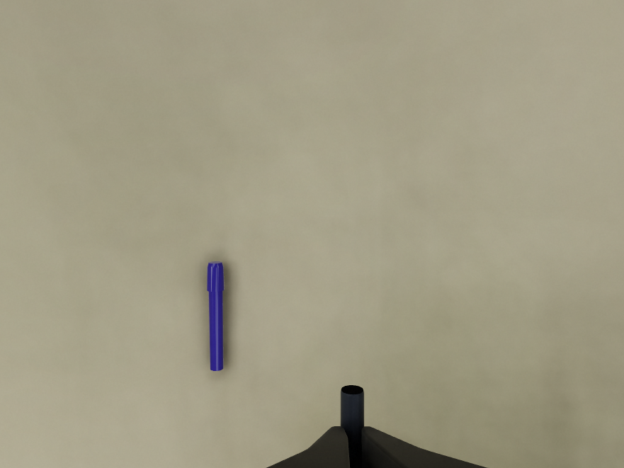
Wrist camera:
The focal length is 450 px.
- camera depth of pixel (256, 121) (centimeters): 20
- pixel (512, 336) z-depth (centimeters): 21
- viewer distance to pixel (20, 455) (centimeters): 22
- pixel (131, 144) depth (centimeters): 21
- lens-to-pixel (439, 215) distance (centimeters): 21
